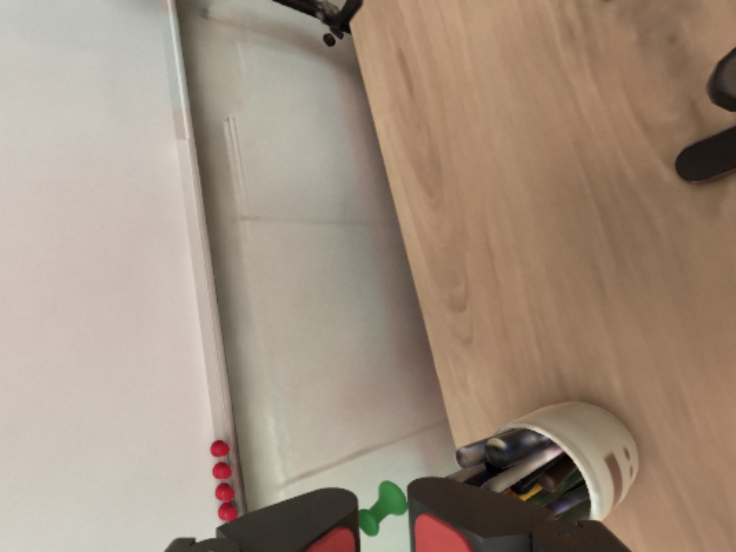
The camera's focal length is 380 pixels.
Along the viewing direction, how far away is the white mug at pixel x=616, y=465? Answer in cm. The white mug at pixel x=616, y=465 is at a depth of 27.8 cm.
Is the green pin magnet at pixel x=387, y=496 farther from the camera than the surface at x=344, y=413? no
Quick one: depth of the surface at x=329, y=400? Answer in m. The distance from the camera to the surface at x=329, y=400 is 0.481 m.
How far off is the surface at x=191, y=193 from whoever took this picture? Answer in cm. The camera is separated from the surface at x=191, y=193 by 42.7 cm.
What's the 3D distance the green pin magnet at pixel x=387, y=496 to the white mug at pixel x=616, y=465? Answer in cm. The direct distance between the green pin magnet at pixel x=387, y=496 and the white mug at pixel x=616, y=465 works out to 19.6 cm.
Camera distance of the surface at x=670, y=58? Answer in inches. The distance between the lens and the surface at x=670, y=58 is 11.3 in.
